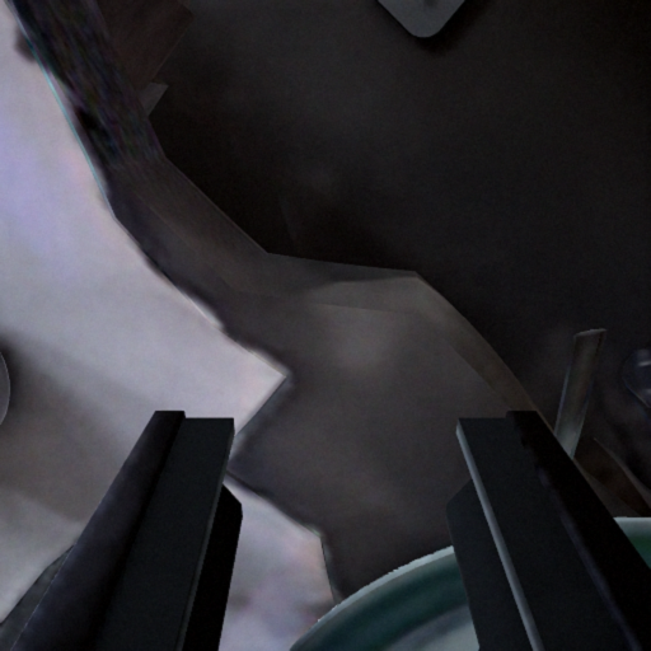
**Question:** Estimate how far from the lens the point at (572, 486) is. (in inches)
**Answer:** 2.6 in

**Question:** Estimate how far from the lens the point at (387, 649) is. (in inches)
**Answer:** 7.3 in

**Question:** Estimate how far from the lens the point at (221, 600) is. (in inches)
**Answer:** 2.8 in

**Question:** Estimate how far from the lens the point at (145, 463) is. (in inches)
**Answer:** 2.7 in

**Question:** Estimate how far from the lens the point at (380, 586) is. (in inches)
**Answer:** 6.4 in

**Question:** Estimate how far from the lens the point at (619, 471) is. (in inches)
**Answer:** 31.6 in

